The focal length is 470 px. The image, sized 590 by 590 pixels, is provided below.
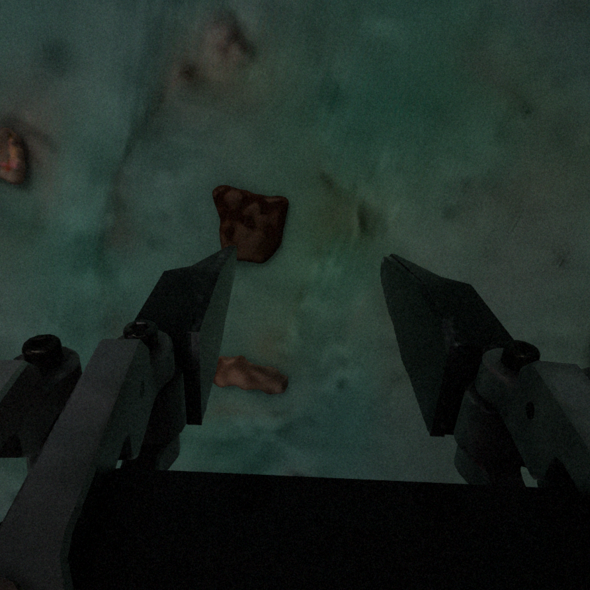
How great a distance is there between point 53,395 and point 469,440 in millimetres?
64

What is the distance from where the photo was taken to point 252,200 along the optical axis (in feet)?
0.55

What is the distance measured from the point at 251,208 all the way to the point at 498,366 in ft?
0.36

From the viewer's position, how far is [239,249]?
0.17 m

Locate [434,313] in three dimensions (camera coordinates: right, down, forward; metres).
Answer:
(0.027, 0.004, 0.093)

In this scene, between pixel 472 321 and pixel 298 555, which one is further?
pixel 472 321

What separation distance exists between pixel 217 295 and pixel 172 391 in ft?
0.10

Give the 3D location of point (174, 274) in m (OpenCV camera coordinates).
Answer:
(-0.026, -0.004, 0.102)

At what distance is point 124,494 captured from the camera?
4.7 centimetres

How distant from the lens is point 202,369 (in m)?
0.09

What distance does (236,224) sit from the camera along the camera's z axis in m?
0.17

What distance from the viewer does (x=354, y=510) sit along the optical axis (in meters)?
0.05

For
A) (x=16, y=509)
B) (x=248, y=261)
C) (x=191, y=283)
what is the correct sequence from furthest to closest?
(x=248, y=261)
(x=191, y=283)
(x=16, y=509)

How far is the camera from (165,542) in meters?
0.04

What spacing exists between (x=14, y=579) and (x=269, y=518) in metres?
0.02

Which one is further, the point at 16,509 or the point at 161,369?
the point at 161,369

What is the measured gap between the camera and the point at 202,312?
87 mm
